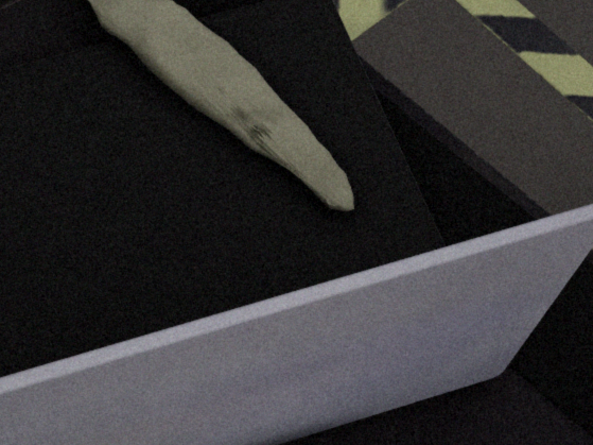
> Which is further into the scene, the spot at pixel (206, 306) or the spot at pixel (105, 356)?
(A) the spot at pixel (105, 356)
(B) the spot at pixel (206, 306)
B
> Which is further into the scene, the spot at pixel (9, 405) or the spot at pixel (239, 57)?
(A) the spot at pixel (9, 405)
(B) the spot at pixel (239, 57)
B
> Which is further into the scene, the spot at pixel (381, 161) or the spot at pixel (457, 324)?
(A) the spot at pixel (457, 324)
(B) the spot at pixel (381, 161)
B
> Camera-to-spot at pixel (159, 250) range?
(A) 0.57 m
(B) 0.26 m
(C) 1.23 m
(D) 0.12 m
C
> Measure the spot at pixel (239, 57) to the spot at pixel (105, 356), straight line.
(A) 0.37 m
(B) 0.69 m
A
